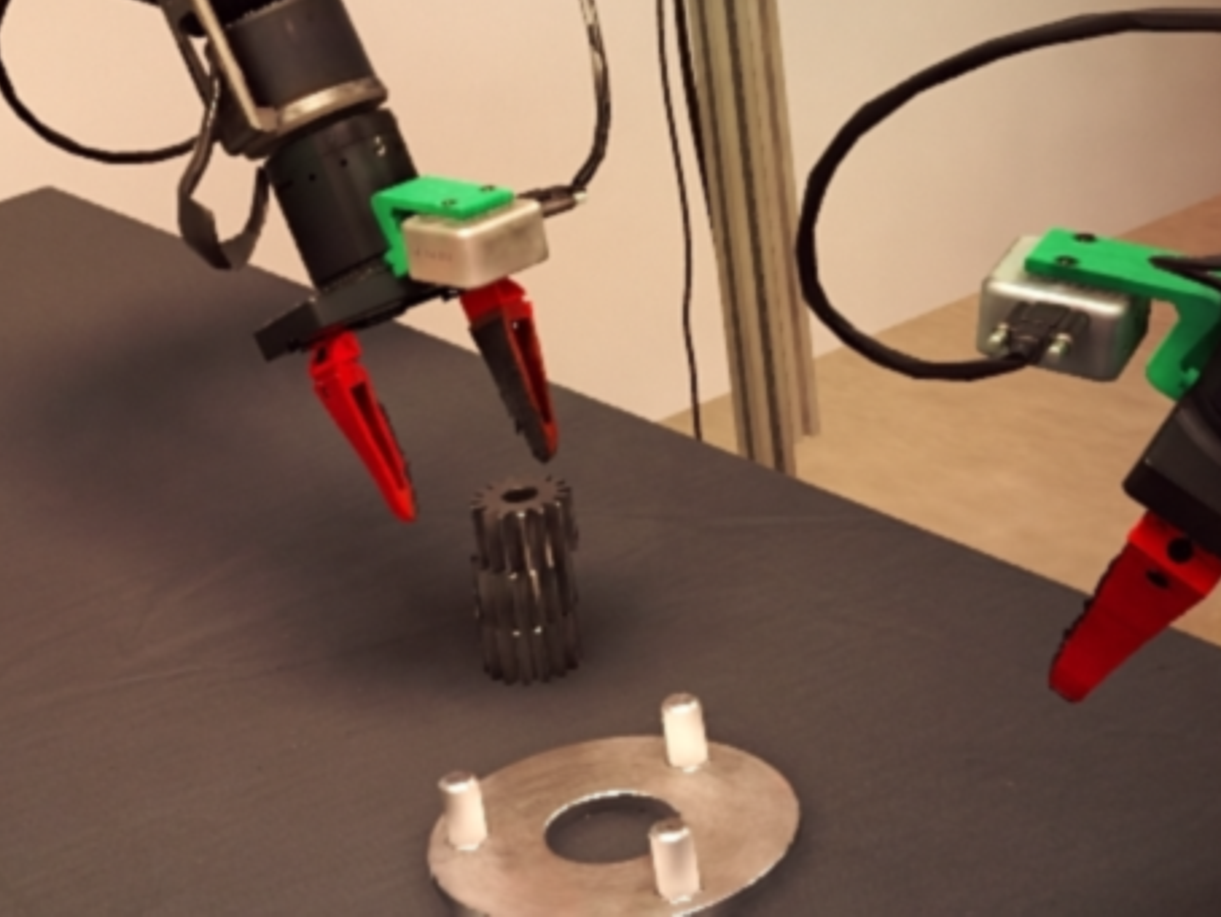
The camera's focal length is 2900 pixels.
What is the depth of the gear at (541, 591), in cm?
124.3
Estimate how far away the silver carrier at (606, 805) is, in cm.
106.5
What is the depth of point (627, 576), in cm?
128.5
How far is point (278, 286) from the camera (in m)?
1.75
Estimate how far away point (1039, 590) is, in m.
1.20
